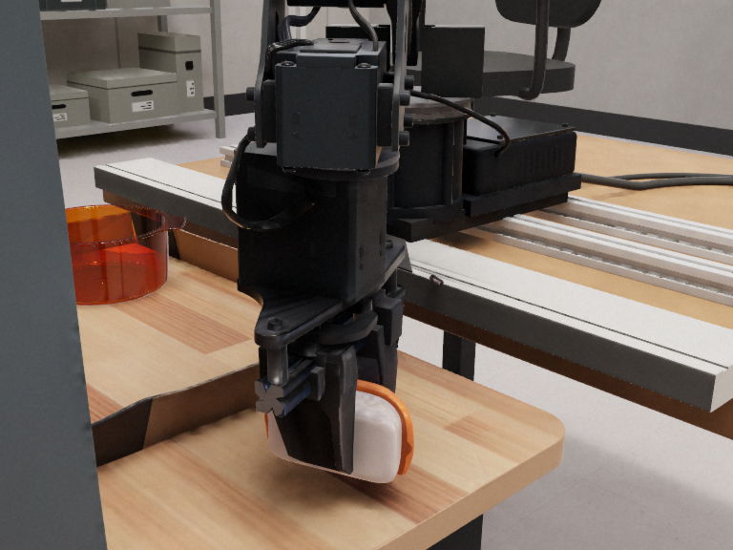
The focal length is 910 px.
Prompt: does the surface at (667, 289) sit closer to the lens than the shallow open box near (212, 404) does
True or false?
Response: False.

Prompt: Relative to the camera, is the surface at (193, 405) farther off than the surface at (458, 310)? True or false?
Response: False.

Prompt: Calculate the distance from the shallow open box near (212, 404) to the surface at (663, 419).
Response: About 50.0 inches.

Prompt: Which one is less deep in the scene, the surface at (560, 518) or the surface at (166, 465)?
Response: The surface at (166, 465).

